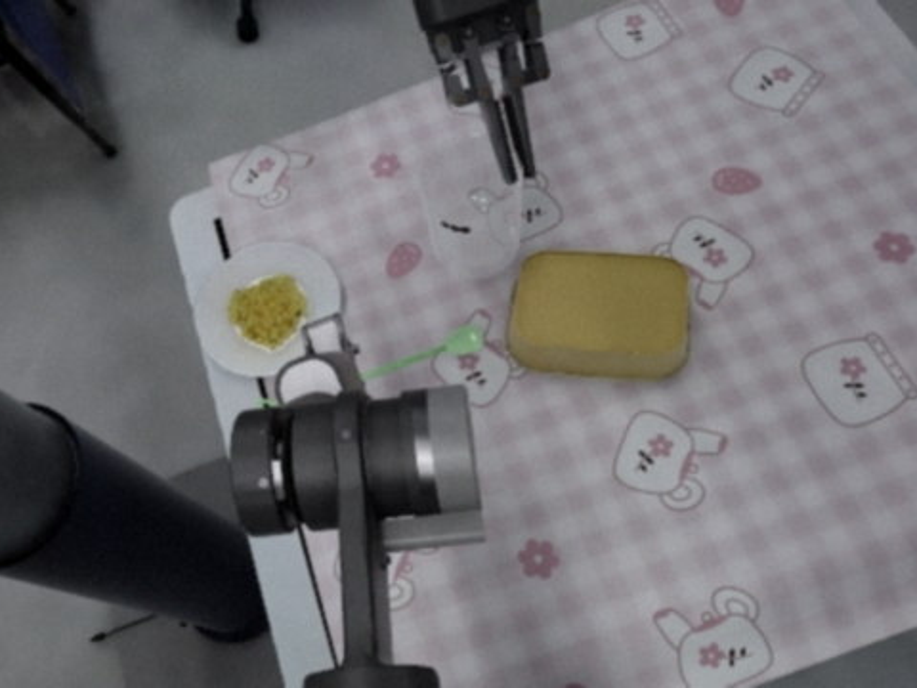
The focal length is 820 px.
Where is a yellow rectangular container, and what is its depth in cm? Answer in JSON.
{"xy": [597, 312], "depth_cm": 76.0}
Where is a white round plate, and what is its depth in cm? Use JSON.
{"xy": [213, 322], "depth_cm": 87.1}
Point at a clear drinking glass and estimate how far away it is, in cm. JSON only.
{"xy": [457, 190], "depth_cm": 71.2}
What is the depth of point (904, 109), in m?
0.83
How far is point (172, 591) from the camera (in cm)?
112.3
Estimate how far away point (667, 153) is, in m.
0.86
